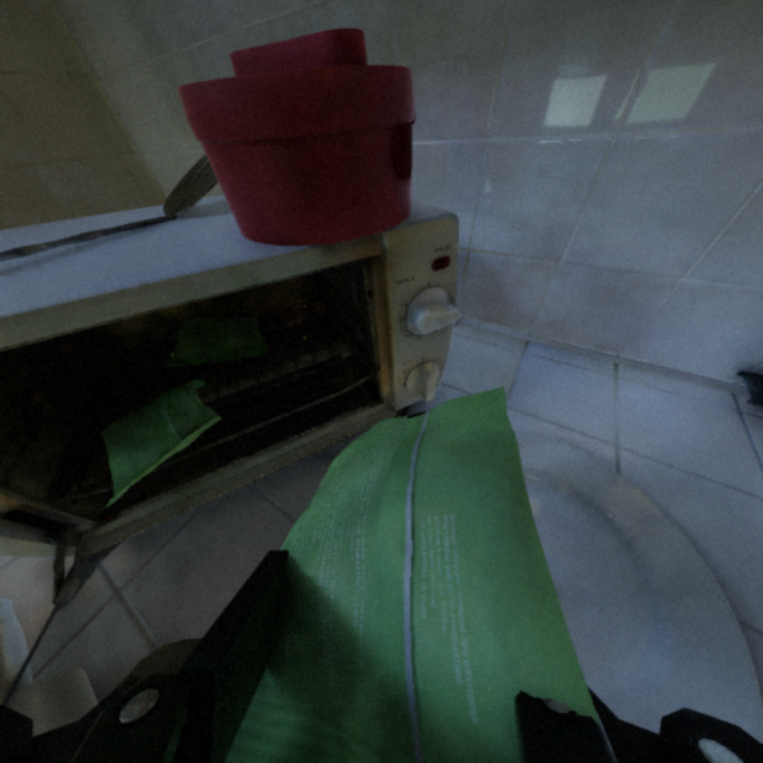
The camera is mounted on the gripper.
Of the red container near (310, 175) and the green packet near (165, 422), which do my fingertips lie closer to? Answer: the red container
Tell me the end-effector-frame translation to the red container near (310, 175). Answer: left by 2.7 cm / up by 16.5 cm / forward by 1.6 cm
